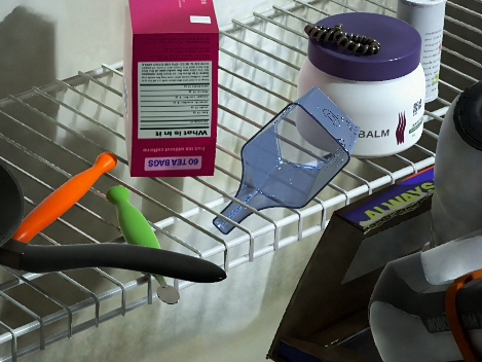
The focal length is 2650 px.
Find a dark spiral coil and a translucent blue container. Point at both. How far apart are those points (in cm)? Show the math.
Dark spiral coil: pixel (368, 43), depth ≈ 207.7 cm
Translucent blue container: pixel (283, 181), depth ≈ 206.4 cm
Difference in the image plane ≈ 12.8 cm
Depth difference = 207.7 - 206.4 = 1.3 cm
Straight-line distance = √(difference in the image plane² + depth difference²) = √(12.8² + 1.3²) = 12.9 cm
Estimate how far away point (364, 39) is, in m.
2.08
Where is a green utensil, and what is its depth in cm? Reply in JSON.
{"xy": [126, 213], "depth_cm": 198.6}
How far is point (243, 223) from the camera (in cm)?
250.0
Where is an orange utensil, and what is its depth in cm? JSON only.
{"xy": [51, 208], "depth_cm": 199.1}
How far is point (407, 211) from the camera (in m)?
1.83
